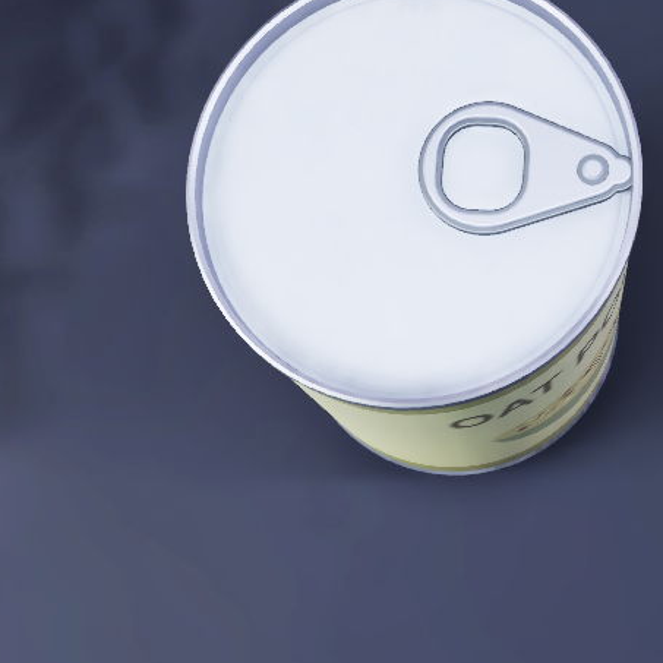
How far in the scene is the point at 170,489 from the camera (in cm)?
27.8

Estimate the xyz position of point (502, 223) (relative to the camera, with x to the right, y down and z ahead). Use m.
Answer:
(0.027, -0.017, 0.189)

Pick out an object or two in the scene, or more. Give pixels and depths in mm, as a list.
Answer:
- round tin can (429,297): 191 mm

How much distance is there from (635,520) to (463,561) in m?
0.040

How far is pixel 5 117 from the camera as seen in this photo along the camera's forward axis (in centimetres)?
30.9

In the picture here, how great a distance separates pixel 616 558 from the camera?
0.254 metres

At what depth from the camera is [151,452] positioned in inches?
11.06

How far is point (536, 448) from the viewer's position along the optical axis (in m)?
0.258

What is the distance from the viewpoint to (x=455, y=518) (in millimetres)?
263

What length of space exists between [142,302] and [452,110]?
4.60 inches

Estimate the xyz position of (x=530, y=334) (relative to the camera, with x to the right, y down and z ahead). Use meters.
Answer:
(0.031, 0.000, 0.186)

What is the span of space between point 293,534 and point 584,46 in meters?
0.129

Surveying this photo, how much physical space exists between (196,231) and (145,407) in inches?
3.76

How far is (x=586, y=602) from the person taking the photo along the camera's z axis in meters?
0.253

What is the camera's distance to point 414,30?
0.202 metres
